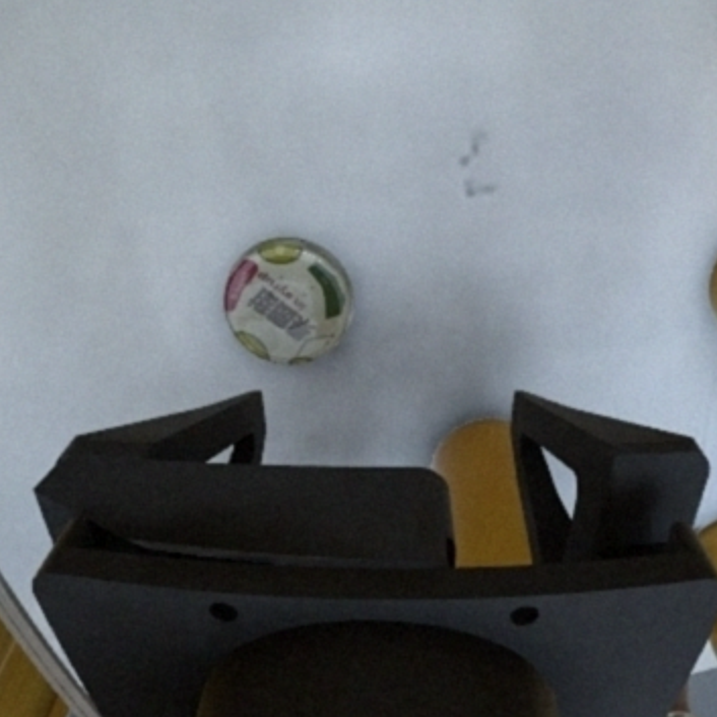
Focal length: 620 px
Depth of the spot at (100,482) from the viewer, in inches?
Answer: 3.8 inches
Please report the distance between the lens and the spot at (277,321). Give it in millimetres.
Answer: 272 millimetres
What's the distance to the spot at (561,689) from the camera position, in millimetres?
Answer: 83 millimetres
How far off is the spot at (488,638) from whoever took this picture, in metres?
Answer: 0.077 metres
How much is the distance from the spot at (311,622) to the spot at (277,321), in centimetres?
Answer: 20.4 centimetres
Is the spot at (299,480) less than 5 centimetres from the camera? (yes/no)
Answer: no
